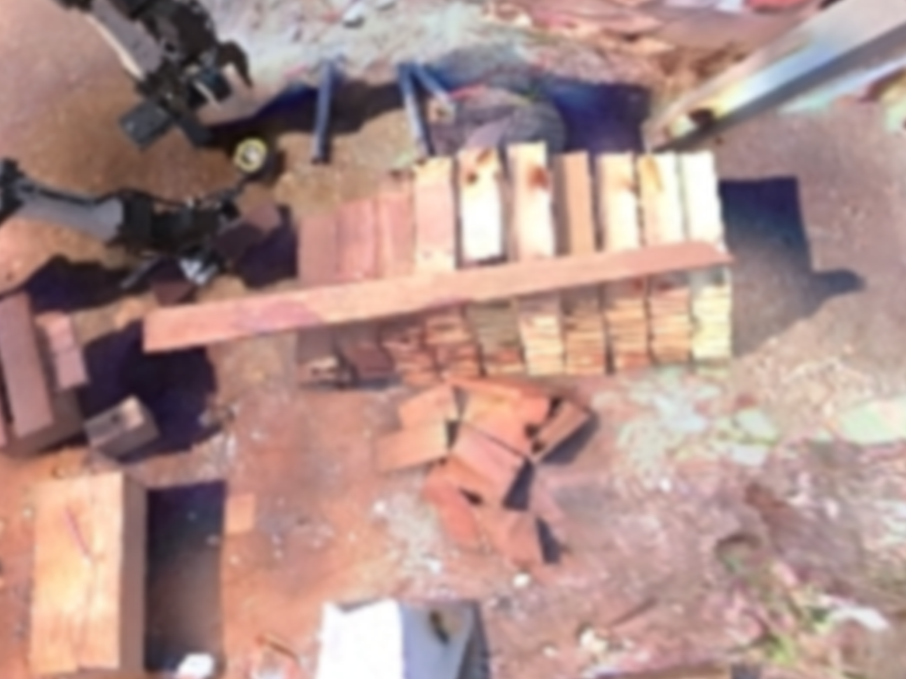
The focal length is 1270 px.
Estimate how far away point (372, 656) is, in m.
1.984
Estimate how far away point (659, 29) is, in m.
2.457
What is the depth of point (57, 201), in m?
2.029
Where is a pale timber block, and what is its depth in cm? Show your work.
Location: (85, 638)
Edge pixels: (86, 678), (91, 476)
Apparent span = √((91 - 86)² + (678 - 476)²) = 202 px
Actual span ≈ 32.0 cm
Depth = focal length × actual span / apparent span = 1270 × 32.0 / 202 = 201.2 cm
